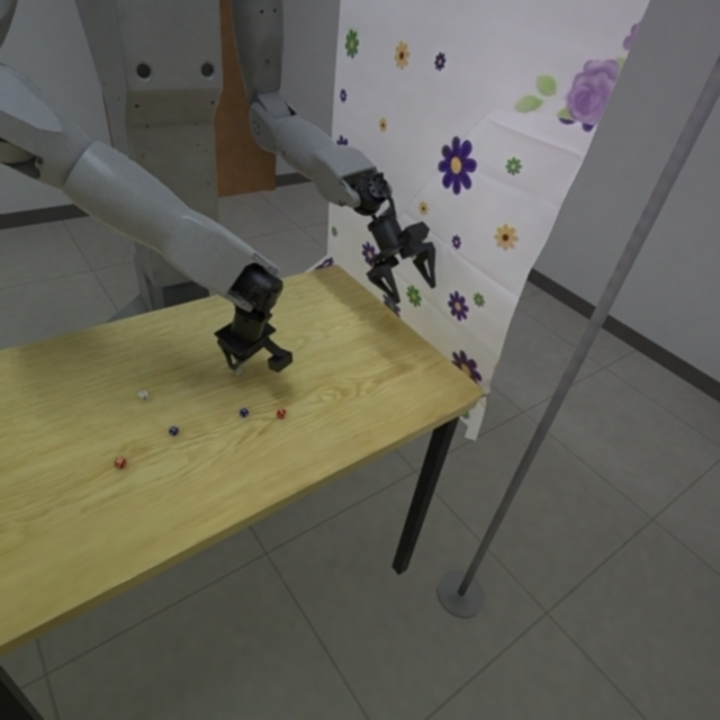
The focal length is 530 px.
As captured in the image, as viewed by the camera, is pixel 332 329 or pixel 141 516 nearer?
pixel 141 516

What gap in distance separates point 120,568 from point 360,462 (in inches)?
16.32

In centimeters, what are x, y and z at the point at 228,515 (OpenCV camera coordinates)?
(-20.7, 24.6, 83.3)

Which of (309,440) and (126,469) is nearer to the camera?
(126,469)

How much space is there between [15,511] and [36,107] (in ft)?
1.909

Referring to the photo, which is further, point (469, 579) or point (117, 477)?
point (469, 579)

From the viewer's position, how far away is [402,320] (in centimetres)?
130.2

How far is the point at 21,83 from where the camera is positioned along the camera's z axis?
0.710m

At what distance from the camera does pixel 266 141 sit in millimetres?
1273

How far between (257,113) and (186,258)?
0.602 metres

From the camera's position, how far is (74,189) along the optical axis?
0.760 metres

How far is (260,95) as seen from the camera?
1256mm

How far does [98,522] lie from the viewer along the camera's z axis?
798 millimetres

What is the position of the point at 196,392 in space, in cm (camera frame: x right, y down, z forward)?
(-32.0, 6.3, 103.1)

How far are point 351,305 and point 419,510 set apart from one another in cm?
55.9

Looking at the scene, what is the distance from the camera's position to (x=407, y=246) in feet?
3.377

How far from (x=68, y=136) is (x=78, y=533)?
57.0 centimetres

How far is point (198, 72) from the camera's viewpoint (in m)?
1.012

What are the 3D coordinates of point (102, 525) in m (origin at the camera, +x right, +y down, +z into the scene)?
(-0.387, 0.250, 0.795)

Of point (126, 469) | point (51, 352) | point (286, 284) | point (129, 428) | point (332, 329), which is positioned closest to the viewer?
point (126, 469)

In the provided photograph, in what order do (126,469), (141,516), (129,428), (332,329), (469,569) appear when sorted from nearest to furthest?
(141,516) < (126,469) < (129,428) < (332,329) < (469,569)

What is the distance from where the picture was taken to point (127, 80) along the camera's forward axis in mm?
957

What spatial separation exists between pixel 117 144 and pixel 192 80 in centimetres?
26.1
